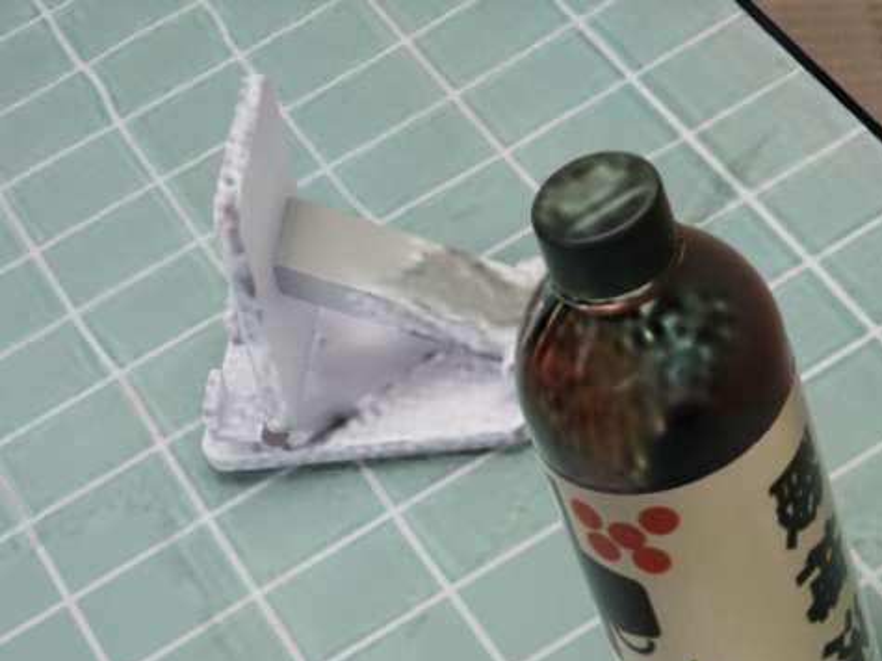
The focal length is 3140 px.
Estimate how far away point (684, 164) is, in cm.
95.4
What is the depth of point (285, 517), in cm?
90.1
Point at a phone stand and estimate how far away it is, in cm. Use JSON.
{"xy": [314, 388], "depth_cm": 92.0}
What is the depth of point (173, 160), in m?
1.02
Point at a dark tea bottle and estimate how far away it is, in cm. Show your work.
Location: (756, 531)
Endpoints: (579, 567), (831, 483)
Size in pixels = √((831 - 579)² + (567 - 483)²) = 266 px
Real size ≈ 6.2 cm
Distance from the camera = focal length × real size / size in pixels = 3140 × 6.2 / 266 = 73.2 cm
